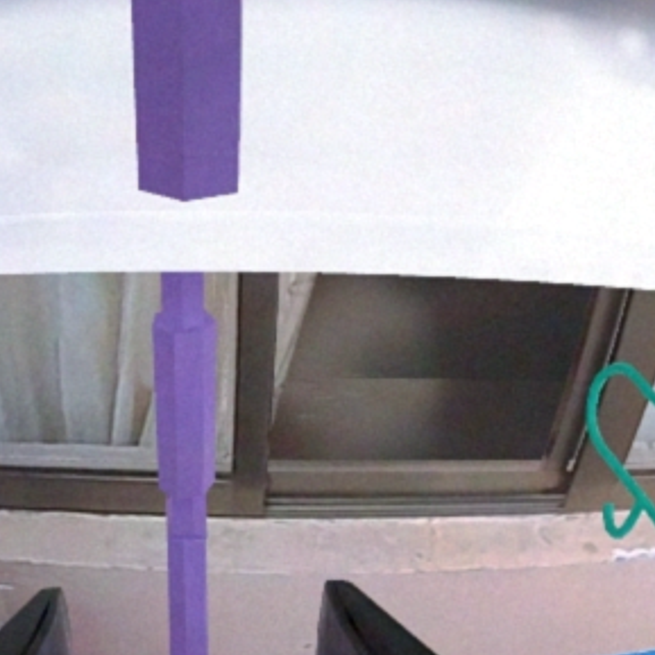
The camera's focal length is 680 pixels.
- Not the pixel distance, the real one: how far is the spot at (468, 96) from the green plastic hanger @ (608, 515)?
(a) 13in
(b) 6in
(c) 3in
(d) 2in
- (a)
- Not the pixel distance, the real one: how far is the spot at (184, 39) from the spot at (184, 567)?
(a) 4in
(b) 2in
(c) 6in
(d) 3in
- (d)
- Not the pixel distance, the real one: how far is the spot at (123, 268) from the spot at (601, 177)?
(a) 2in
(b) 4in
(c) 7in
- (a)
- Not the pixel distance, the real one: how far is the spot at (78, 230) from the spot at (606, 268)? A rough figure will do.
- 2in
